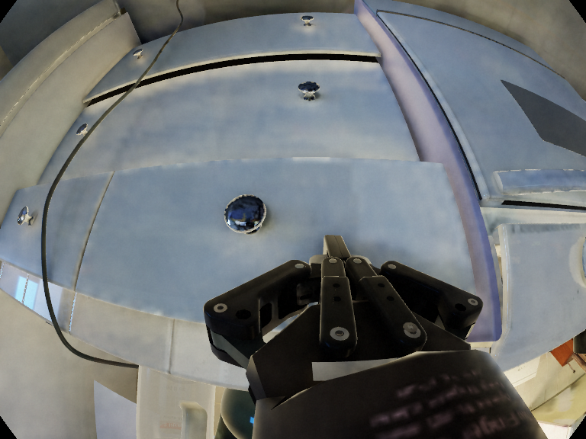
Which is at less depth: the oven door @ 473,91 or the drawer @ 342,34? the oven door
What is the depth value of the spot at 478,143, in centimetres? around 19.5 centimetres
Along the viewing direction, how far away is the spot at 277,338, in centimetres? around 7.6 centimetres
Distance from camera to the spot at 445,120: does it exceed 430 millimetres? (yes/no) no
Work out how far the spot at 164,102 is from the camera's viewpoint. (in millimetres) around 369 millimetres
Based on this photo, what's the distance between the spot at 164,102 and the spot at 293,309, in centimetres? around 43.2 centimetres
